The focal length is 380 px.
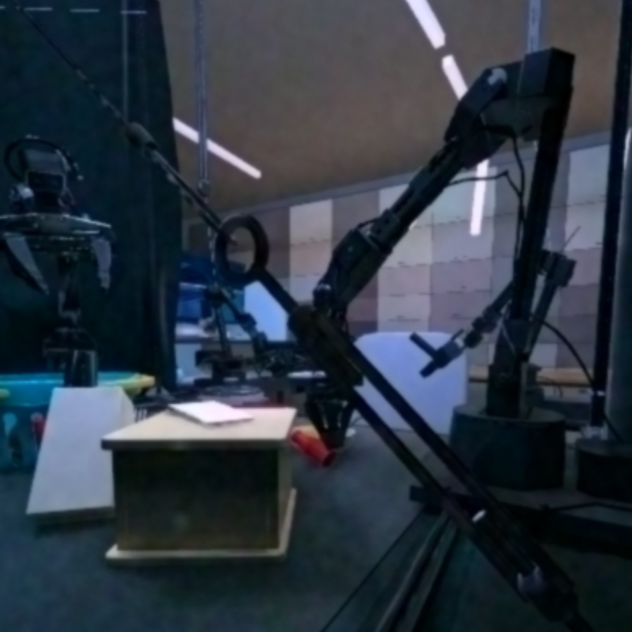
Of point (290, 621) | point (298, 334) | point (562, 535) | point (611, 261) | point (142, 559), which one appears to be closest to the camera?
point (298, 334)

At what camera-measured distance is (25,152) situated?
535 millimetres

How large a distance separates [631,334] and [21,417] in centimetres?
85.7

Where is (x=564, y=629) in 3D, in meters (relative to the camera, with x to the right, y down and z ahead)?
(0.166, 0.210, 0.207)

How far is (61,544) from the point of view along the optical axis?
1.085ft

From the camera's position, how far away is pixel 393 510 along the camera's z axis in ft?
1.276

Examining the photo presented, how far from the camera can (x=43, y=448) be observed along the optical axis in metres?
0.393

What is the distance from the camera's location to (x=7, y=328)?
3.279ft

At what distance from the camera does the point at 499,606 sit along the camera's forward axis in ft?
0.756

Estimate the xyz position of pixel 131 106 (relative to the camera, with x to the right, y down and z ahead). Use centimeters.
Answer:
(-55.9, -60.5, 135.4)

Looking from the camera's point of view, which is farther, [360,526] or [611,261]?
[611,261]

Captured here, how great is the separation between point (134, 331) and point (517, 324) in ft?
3.723

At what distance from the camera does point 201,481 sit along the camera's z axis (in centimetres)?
30.2

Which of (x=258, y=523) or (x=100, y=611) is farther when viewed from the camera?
(x=258, y=523)

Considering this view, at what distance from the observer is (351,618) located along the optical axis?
0.735 feet

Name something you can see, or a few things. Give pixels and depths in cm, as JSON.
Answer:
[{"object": "white cleaver", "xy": [219, 414], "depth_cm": 37.6}, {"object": "teal basket", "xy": [15, 398], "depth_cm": 52.3}, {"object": "wooden box", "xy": [165, 512], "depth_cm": 30.0}]

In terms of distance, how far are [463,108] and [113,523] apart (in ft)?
1.883

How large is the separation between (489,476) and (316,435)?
0.308 meters
